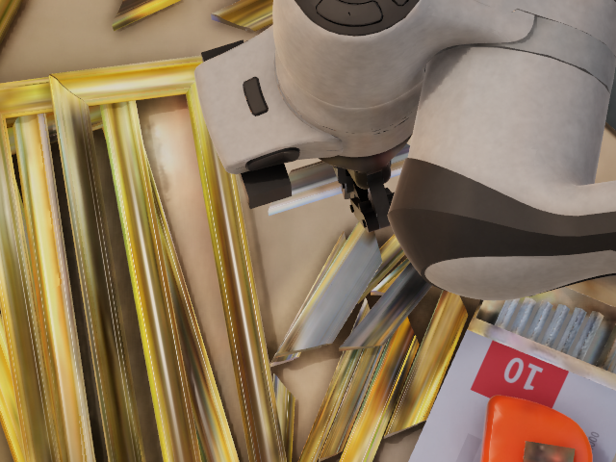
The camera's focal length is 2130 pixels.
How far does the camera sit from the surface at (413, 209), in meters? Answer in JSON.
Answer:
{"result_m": 1.05}
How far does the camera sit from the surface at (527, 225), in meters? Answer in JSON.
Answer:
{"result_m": 1.03}
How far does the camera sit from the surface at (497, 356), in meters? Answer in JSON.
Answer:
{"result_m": 1.41}
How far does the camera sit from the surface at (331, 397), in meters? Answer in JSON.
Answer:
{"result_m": 1.42}
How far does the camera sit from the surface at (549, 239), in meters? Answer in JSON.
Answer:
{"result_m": 1.03}
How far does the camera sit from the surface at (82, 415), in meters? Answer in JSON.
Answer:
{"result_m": 1.41}
